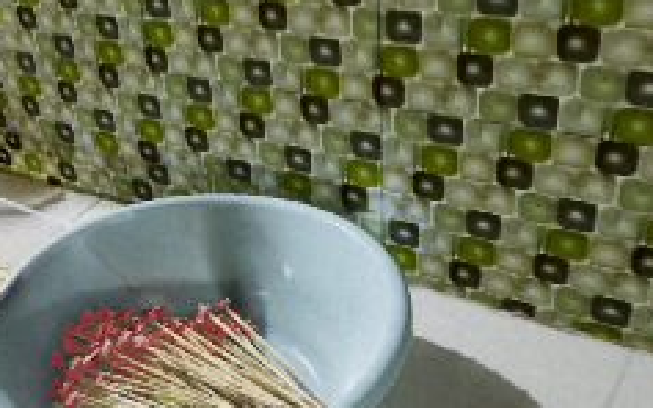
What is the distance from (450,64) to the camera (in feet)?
2.19

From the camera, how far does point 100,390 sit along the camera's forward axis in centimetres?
64.7

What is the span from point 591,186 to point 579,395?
163mm

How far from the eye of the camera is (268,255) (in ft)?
2.40

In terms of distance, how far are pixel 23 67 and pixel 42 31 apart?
0.228 ft

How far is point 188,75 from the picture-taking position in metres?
0.81

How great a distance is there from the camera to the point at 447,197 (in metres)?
0.73

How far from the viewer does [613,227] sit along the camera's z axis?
2.197 feet

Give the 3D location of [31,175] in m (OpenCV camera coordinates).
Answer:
(-0.385, -0.039, 1.028)

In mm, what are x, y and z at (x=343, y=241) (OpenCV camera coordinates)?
(12, 31, 680)

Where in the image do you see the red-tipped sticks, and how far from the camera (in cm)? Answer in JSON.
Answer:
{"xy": [158, 362], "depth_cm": 66.6}

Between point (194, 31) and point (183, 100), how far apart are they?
8.0cm

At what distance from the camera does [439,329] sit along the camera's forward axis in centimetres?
74.0

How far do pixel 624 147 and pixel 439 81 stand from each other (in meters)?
0.14

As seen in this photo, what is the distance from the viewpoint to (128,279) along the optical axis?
2.379ft
